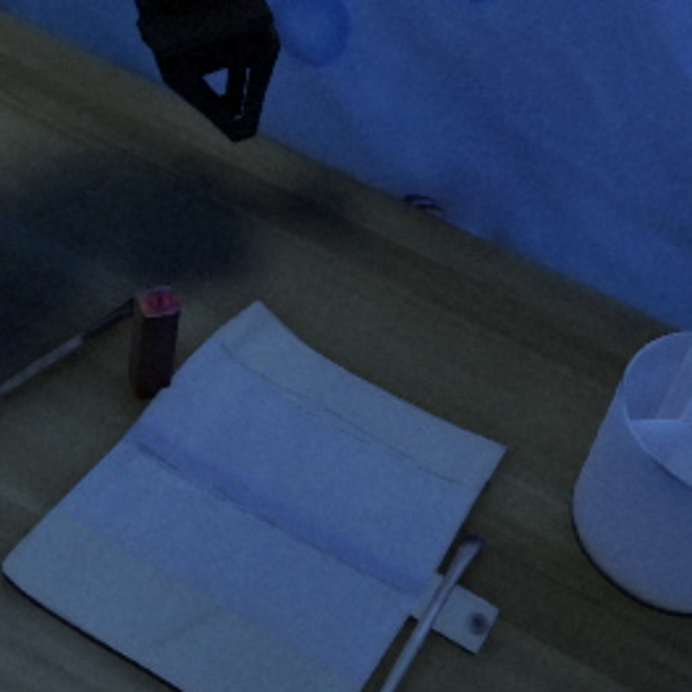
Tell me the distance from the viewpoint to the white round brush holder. Maybe 66.6 centimetres.
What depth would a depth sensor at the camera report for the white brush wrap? The camera is 69.6 centimetres from the white brush wrap.
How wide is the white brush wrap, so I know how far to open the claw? Probably around 19.4 centimetres.
